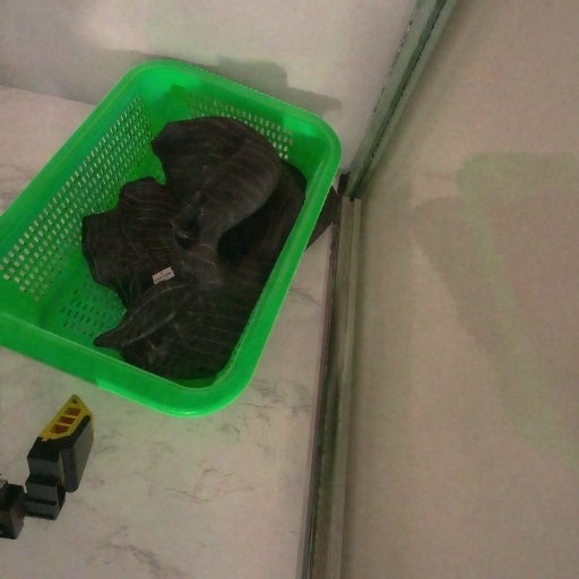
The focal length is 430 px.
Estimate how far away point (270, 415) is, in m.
0.447
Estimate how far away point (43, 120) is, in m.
0.566
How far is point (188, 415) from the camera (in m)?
0.342
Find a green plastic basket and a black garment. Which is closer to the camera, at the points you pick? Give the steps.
Green plastic basket: at (320, 163), depth ≈ 49.9 cm
Black garment: at (219, 234), depth ≈ 40.5 cm
Comparison: 40.5 < 49.9
Closer: black garment
